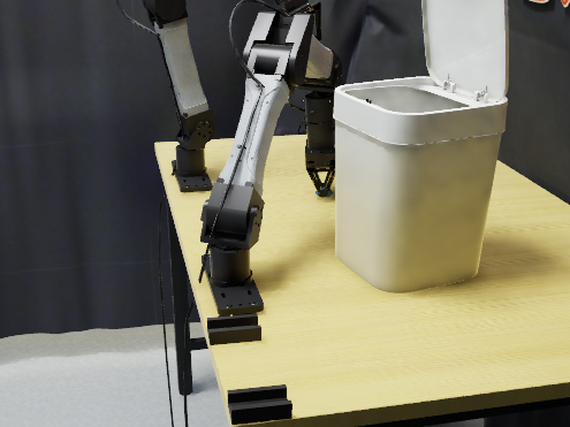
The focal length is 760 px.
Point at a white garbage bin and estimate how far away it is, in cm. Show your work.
Pixel: (427, 197)
Endpoints: (335, 141), (499, 141)
Apparent size = 499 − 335 = 164 px
Actual size ≈ 25.3 cm
Distance from the camera = focal length × actual size / apparent size = 760 × 25.3 / 164 = 117.2 cm
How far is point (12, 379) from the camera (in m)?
2.274
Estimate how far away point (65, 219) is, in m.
2.181
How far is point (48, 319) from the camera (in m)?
2.301
